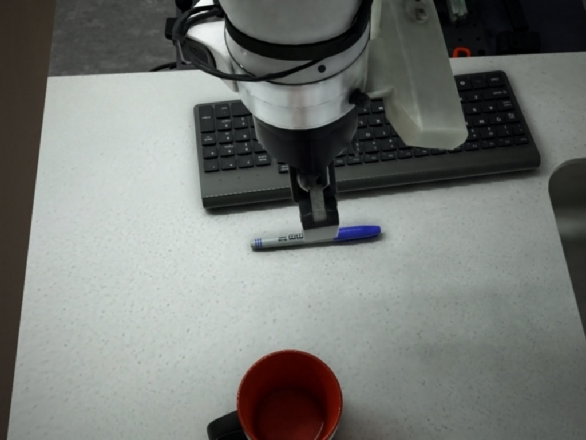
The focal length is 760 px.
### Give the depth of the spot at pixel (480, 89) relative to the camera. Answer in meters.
The z-distance from the camera to the spot at pixel (480, 89) is 0.878 meters.

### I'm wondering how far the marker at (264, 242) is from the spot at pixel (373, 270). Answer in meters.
The distance separating the spot at pixel (373, 270) and the marker at (264, 242) is roughly 0.117 meters.

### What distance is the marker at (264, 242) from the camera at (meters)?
From where the picture was taken, the marker at (264, 242) is about 0.785 meters away.

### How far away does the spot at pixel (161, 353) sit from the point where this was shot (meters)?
From the look of it, the spot at pixel (161, 353) is 0.739 meters from the camera.

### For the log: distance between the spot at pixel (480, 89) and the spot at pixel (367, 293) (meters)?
Straight-line distance, the spot at pixel (480, 89) to the spot at pixel (367, 293): 0.287 meters.

